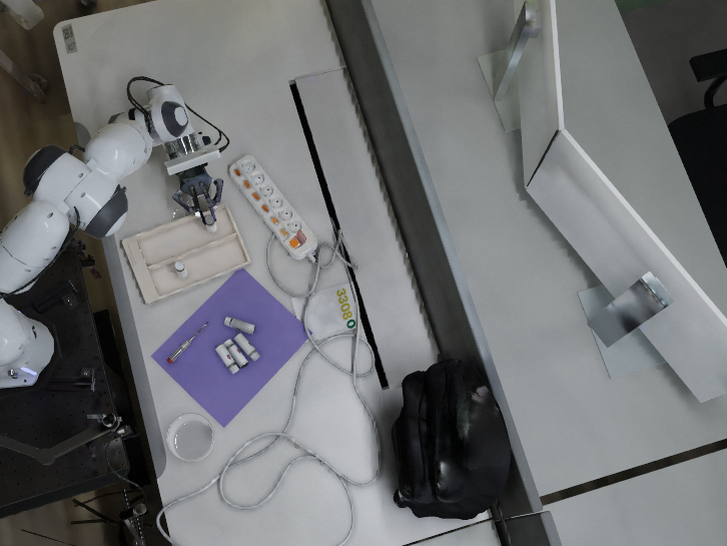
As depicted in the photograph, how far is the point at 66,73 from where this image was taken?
256.3 centimetres

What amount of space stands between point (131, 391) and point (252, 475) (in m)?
0.901

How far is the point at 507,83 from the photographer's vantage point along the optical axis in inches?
98.68

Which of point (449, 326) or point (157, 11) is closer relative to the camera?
point (449, 326)

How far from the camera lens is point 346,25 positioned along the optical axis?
97.82 inches

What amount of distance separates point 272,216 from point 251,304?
230 mm

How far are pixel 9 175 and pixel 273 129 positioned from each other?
1.181 m

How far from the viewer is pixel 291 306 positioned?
2.413m

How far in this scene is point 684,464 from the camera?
2.354m

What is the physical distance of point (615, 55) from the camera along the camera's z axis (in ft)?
8.779

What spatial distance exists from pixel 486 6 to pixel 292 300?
102.5 cm

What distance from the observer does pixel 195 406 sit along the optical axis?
2327 mm

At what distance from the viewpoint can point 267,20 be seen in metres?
2.645

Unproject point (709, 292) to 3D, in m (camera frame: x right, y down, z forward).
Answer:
(0.910, 0.050, 2.488)

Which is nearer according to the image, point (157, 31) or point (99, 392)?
point (99, 392)

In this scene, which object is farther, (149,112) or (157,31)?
(157,31)

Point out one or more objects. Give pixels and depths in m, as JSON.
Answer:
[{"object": "black backpack", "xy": [441, 453], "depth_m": 1.916}, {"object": "box", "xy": [183, 245], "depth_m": 2.440}, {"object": "white power strip", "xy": [257, 189], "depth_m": 2.454}, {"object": "clear container", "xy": [183, 431], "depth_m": 2.307}, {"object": "purple paper", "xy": [233, 397], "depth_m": 2.337}]

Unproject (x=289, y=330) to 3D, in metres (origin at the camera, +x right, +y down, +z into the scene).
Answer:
(-0.186, 0.144, 2.389)
